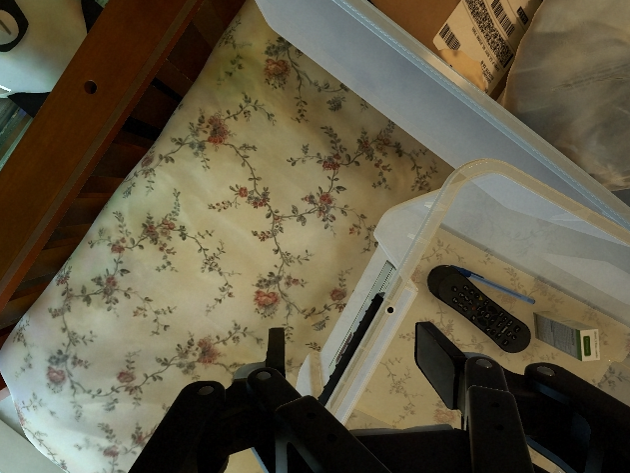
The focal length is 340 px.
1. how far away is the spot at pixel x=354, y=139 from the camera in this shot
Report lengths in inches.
around 19.3 in
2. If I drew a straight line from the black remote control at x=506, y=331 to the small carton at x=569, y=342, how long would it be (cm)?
around 7.7 cm
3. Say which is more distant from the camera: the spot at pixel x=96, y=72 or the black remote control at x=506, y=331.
the black remote control at x=506, y=331
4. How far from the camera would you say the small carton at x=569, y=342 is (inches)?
around 19.1 in
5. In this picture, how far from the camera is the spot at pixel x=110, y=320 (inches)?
around 19.7 in
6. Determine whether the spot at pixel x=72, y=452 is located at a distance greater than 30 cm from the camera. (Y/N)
Y
